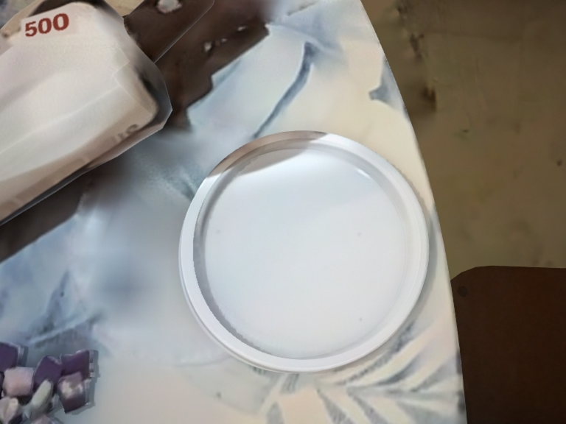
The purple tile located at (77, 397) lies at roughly 241 millimeters from the camera.
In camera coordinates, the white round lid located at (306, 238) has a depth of 256 millimeters.
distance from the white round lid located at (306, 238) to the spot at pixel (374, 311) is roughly 47 millimeters
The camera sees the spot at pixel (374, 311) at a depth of 244 millimeters.
